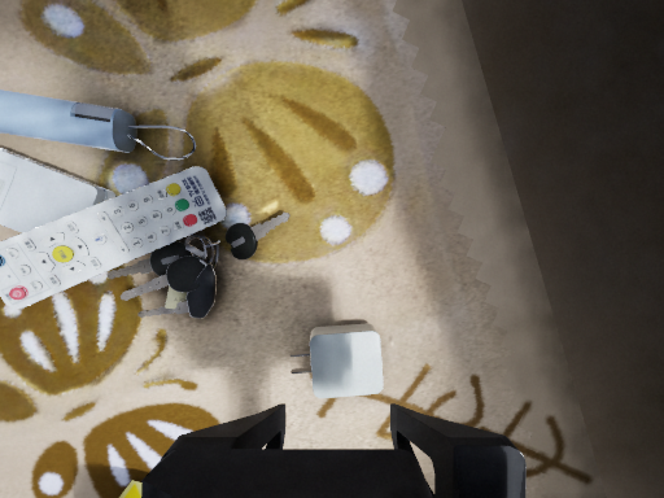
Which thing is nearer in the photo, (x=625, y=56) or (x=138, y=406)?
(x=625, y=56)

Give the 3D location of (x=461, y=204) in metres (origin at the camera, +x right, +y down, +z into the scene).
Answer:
(0.101, -0.035, 0.232)

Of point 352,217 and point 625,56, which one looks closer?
point 625,56

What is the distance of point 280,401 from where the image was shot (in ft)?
0.813

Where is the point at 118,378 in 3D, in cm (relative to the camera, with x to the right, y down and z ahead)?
(-16.7, 10.1, 23.3)

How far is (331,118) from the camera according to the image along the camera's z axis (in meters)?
0.227

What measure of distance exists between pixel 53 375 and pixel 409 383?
0.919 ft

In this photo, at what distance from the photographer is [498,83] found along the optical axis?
0.561ft

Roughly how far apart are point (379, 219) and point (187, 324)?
6.77 inches

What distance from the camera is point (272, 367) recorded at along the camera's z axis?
0.797ft

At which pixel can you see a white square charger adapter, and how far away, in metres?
[340, 371], 0.212 metres

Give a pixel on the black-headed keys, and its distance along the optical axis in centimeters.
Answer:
(188,266), 22.2 centimeters

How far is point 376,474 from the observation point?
0.073m

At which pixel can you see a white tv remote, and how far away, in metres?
(66, 257), 0.195 metres

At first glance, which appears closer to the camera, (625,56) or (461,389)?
(625,56)

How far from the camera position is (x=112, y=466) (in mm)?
246

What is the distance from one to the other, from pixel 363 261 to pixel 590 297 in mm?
138

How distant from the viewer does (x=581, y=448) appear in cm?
24.5

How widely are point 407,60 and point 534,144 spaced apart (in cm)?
11.6

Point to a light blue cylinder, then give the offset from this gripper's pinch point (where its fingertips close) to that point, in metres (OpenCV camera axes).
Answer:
(16, 108), offset (-0.216, -0.183, 0.044)

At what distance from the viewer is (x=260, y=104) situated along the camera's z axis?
8.84 inches
